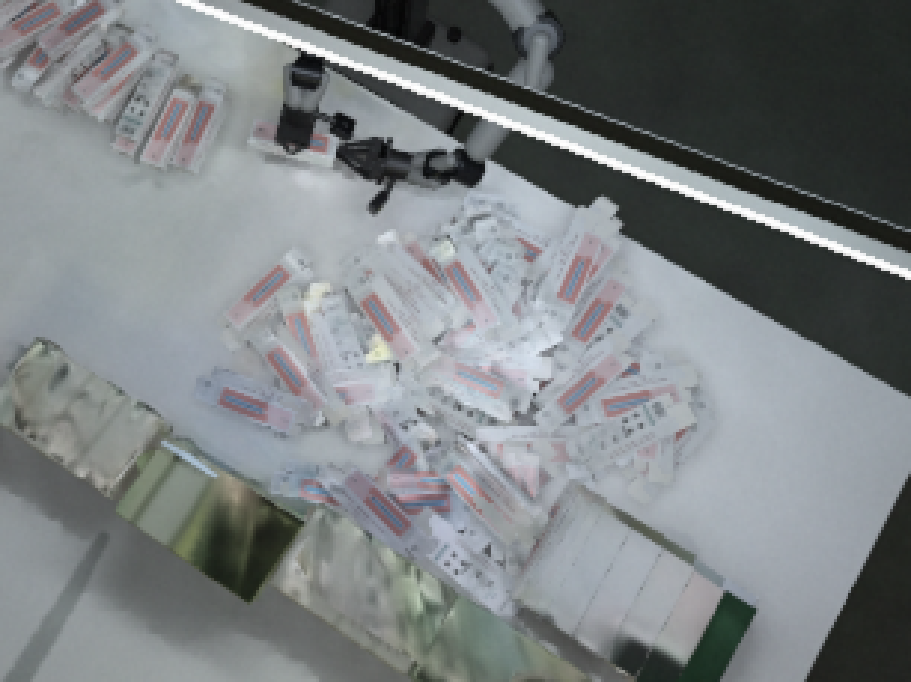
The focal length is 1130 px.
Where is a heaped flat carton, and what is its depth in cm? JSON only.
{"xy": [632, 427], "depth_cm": 217.2}
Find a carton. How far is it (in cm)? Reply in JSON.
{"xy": [632, 561], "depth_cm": 205.8}
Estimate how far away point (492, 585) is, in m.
2.12
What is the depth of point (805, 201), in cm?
118.8
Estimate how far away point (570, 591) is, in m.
2.05
